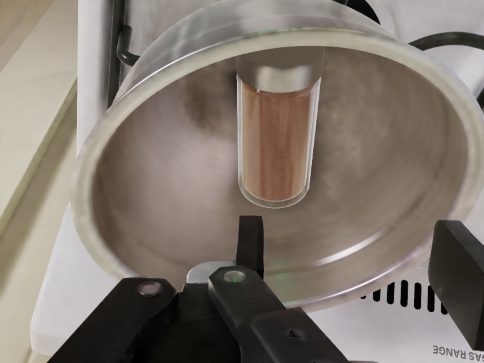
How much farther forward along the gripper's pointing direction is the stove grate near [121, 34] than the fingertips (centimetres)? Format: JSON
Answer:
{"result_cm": 16.0}
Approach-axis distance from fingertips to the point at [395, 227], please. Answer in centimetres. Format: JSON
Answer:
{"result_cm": 10.7}
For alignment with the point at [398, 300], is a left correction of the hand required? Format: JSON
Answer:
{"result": false}
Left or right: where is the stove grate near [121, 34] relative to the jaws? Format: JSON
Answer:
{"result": "left"}
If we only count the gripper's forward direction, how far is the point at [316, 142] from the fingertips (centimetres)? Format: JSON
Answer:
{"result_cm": 15.7}
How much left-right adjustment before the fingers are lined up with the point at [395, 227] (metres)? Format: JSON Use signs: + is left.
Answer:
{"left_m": -0.048}
